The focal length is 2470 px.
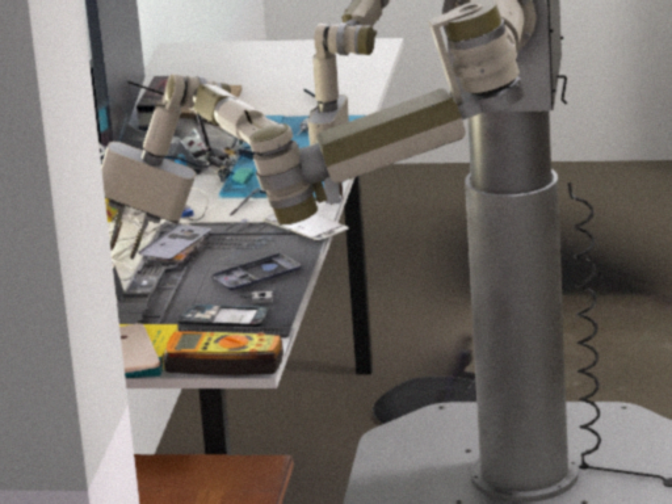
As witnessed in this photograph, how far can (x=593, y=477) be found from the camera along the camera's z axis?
14.425ft

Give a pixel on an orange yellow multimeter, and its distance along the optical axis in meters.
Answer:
(235, 356), 3.881 meters

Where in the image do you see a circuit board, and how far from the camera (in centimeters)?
[239, 313], 409.7 centimeters

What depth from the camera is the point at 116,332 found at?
10.894 ft

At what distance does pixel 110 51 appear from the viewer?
4.650 m

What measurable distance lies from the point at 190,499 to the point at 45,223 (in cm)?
90.1

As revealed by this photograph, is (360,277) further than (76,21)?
Yes

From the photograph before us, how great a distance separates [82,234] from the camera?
10.317ft

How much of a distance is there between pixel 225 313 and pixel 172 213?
0.187 metres

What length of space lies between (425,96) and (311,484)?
5.346 feet

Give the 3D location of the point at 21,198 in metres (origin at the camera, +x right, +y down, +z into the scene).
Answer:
(-0.382, -0.065, 3.010)

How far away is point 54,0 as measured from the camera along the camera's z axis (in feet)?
9.910

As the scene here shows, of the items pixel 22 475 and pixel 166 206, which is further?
pixel 166 206

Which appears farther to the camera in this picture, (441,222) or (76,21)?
(441,222)

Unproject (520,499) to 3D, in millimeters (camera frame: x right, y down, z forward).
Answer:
(323, 433, 4330)

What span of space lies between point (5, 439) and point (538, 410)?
1.370 metres

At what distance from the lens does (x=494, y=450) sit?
433.4 centimetres

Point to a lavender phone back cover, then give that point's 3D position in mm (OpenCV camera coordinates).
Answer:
(175,239), at (-284, -22, 4376)

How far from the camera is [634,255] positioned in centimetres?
615.5

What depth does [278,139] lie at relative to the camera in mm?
3670
